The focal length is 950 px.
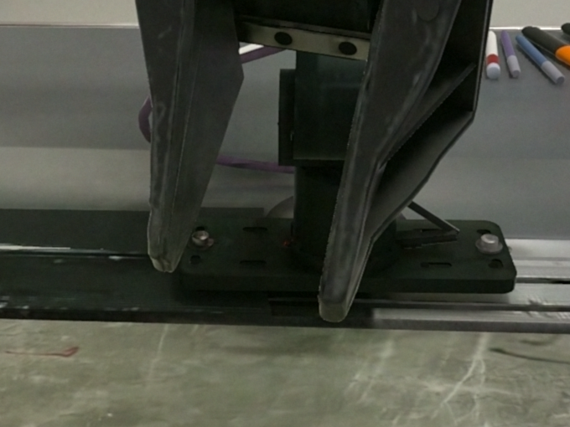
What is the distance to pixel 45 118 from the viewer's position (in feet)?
2.639

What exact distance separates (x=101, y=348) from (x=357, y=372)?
0.144 metres

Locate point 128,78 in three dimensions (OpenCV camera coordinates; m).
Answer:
(-0.147, -0.127, 0.892)

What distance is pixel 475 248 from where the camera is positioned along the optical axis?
0.587 m

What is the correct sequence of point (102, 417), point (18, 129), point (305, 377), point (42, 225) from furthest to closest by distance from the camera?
point (18, 129) → point (42, 225) → point (305, 377) → point (102, 417)

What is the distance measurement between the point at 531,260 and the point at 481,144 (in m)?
0.175

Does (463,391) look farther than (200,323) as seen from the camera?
No

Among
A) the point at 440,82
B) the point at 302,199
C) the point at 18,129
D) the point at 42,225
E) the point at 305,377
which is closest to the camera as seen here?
the point at 440,82

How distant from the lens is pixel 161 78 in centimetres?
24.6

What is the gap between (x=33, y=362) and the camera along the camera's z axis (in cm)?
51.9

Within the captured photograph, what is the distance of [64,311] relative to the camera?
558 mm

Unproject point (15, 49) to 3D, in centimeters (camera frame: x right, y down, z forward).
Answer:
(-27.4, -16.7, 96.0)

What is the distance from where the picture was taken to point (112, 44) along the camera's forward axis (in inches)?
38.44

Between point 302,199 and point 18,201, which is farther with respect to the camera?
point 18,201

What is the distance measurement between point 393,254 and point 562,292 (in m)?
0.109

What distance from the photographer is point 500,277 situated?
1.833 ft

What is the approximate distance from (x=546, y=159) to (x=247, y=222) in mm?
267

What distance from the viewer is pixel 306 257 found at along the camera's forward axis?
560 millimetres

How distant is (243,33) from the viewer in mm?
295

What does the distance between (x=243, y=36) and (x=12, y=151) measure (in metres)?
0.492

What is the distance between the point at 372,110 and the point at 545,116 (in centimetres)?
62.5

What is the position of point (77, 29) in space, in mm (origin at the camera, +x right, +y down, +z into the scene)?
(-224, -198, 1019)

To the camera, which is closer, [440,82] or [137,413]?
[440,82]
